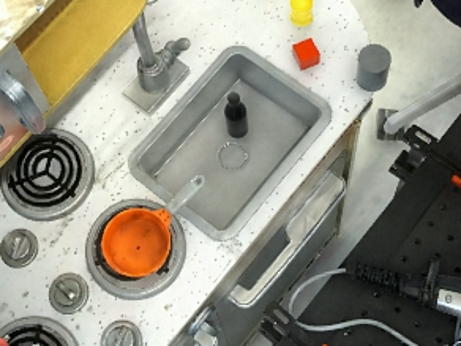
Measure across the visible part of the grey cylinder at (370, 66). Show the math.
Real span ≈ 4.1 cm
Opposite edges: (357, 64), (388, 70)
Apparent span = √((388 - 357)² + (70 - 64)²) = 32 px
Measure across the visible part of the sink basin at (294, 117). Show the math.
Real span ≈ 18.6 cm
Opposite edges: (180, 97), (280, 181)
Apparent span = √((280 - 180)² + (181 - 97)²) = 131 px
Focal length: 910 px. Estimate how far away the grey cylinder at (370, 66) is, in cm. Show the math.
Depth = focal length × real span / apparent span = 910 × 4.1 / 32 = 116.6 cm
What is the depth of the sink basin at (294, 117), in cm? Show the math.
Depth = focal length × real span / apparent span = 910 × 18.6 / 131 = 129.2 cm
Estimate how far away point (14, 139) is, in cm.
102.9
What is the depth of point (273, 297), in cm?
161.6
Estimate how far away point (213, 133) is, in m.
1.344
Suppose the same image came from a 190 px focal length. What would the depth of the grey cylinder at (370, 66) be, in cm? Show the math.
Depth = focal length × real span / apparent span = 190 × 4.1 / 32 = 24.3 cm
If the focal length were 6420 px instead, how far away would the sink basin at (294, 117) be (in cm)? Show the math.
Depth = focal length × real span / apparent span = 6420 × 18.6 / 131 = 911.5 cm
